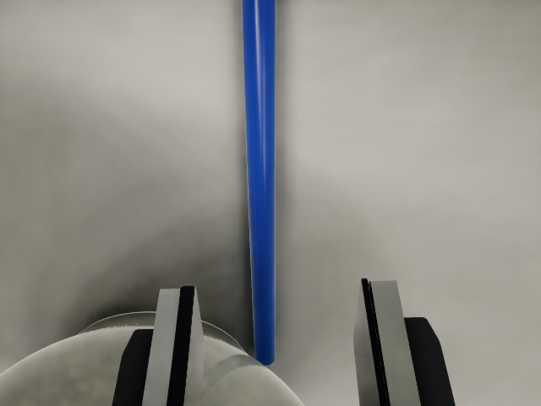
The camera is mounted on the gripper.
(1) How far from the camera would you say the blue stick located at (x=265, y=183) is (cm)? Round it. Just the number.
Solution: 19
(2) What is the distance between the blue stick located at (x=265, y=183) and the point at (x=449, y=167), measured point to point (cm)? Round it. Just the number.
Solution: 6
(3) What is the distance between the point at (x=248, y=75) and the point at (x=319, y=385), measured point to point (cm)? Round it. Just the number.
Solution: 16
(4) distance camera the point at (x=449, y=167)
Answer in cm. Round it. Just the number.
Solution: 19
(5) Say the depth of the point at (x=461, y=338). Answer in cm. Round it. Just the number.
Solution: 25
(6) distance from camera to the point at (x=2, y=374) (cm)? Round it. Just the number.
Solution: 20
